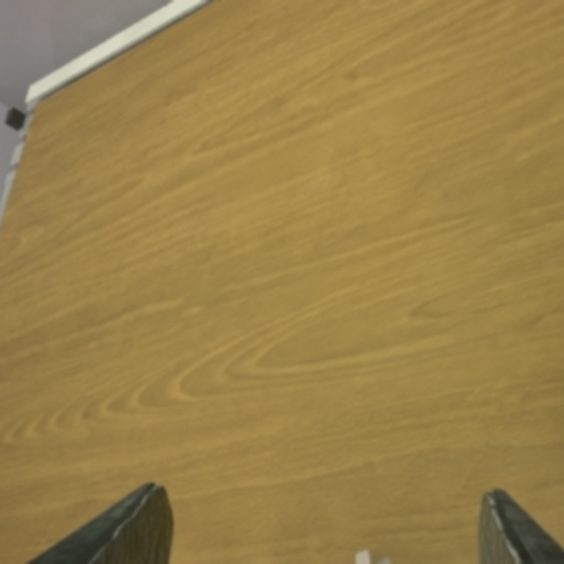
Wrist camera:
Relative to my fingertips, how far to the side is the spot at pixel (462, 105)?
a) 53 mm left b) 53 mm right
b
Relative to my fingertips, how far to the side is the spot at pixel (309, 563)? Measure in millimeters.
18 mm left
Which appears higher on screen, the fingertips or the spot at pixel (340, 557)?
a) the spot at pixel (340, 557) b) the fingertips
b
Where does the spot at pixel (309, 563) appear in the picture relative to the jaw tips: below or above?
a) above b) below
b
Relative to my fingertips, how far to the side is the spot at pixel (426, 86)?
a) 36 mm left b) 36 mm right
b
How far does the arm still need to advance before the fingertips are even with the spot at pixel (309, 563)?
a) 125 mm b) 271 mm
a
